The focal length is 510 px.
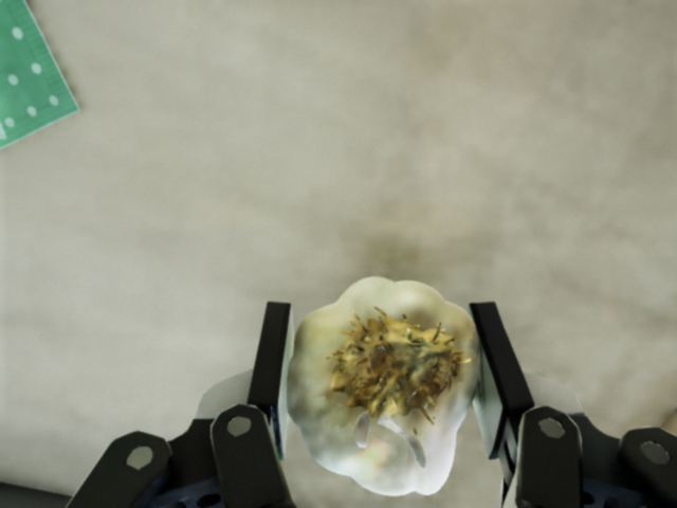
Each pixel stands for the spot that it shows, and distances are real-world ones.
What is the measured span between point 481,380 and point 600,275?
7.4 cm

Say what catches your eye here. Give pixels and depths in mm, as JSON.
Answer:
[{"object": "white garlic bulb", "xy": [363, 379], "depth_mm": 115}]

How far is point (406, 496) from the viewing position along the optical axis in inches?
9.13

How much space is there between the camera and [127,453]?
0.328 feet

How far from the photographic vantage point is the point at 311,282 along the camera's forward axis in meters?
0.177

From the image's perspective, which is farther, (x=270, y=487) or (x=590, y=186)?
(x=590, y=186)

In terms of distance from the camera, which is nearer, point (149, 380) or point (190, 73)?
point (190, 73)

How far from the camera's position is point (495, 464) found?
0.723ft

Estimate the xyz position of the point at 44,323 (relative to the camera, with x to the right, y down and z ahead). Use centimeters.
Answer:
(-10.9, 2.6, 18.8)

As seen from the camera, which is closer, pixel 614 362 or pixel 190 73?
pixel 190 73

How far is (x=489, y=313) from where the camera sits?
0.137 meters

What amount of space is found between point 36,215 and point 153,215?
0.039m

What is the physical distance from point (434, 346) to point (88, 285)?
5.01 inches

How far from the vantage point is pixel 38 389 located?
0.204m

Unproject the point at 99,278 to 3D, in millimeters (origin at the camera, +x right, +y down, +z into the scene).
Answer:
(-84, 9, 178)

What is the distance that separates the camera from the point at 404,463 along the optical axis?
114mm

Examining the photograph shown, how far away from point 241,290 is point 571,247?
11.3 centimetres

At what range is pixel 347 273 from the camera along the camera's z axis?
17.5cm
